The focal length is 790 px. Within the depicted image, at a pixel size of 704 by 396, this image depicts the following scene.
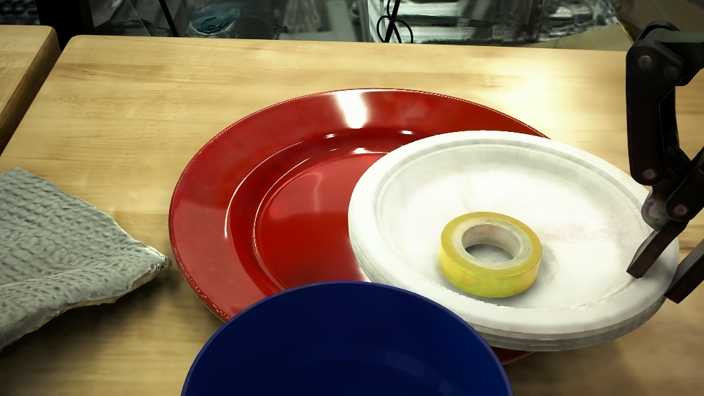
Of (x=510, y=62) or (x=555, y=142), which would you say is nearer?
(x=555, y=142)

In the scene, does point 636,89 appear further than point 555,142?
No

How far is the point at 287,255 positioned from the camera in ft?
1.52

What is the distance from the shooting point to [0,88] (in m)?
0.60

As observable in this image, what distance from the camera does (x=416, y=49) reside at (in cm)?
67.3

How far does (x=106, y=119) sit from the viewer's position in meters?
0.58

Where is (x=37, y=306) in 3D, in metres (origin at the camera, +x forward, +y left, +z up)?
(0.373, 0.148, -0.051)

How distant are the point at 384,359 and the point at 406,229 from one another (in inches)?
5.28

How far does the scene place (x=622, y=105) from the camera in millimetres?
612

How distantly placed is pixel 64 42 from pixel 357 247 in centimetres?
90.2

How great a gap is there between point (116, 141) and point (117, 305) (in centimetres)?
16.0

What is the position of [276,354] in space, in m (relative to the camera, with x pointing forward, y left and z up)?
(0.251, 0.024, -0.050)

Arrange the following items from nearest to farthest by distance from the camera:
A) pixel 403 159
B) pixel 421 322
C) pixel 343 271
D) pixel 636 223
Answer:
pixel 421 322 → pixel 636 223 → pixel 403 159 → pixel 343 271

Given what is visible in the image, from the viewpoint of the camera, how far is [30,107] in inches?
23.05

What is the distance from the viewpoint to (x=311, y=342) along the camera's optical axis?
0.837ft

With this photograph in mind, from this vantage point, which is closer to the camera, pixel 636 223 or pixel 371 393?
pixel 371 393

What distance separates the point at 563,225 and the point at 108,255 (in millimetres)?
250

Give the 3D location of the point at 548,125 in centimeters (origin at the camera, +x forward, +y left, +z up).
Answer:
(58.7, -14.6, 5.4)

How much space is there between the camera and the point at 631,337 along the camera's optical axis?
0.43 meters

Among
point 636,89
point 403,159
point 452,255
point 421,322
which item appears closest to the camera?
point 421,322

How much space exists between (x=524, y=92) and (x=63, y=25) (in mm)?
744

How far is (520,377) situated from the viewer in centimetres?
40.3

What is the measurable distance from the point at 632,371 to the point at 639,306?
0.10m
